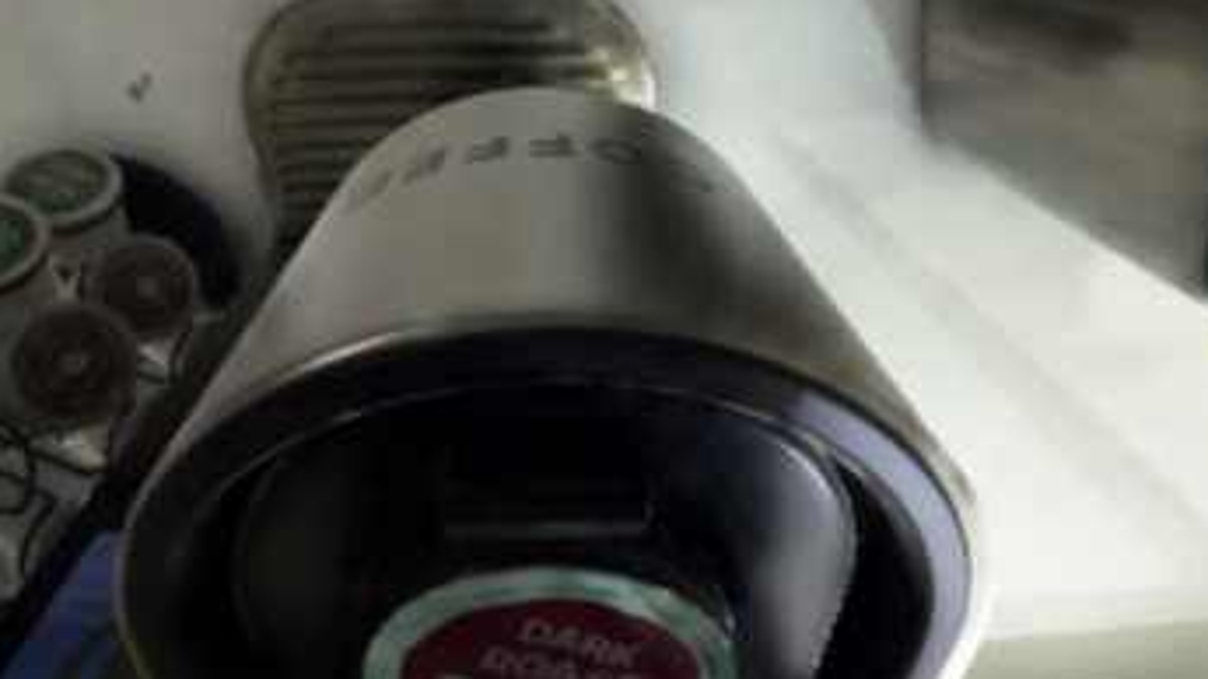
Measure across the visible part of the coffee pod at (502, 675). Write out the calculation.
Actual size ≈ 4.9 cm
Opposite edges: (365, 675), (735, 675)
Size in the image = 735 - 365 = 370 px
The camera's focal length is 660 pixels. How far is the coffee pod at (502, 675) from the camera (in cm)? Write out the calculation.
Depth = focal length * actual size / size in the image = 660 * 4.9 / 370 = 8.7 cm
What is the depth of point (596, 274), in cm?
7.2
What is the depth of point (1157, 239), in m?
0.219
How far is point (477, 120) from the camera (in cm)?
12.5
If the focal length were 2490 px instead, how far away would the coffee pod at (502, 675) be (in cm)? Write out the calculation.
Depth = focal length * actual size / size in the image = 2490 * 4.9 / 370 = 33.0 cm
